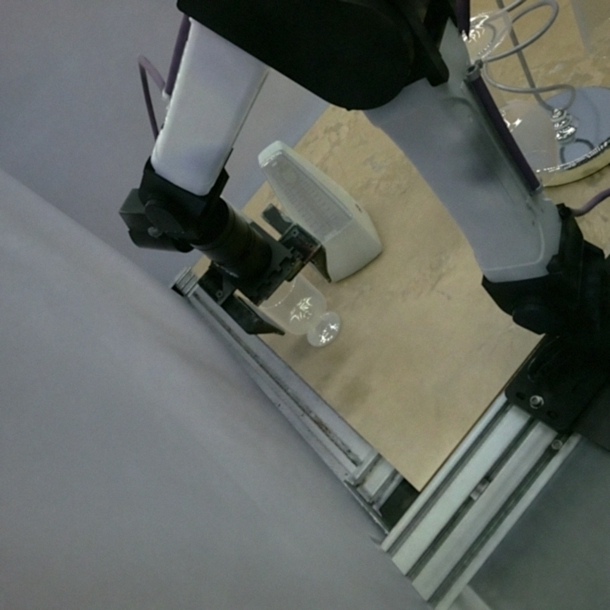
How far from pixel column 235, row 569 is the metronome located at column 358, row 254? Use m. It's about 0.537 m.
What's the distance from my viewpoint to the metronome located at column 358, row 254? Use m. Approximately 0.754 m.
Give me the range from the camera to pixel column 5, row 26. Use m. I'd estimate 0.822 m.
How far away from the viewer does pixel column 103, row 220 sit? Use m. 1.002 m or so.
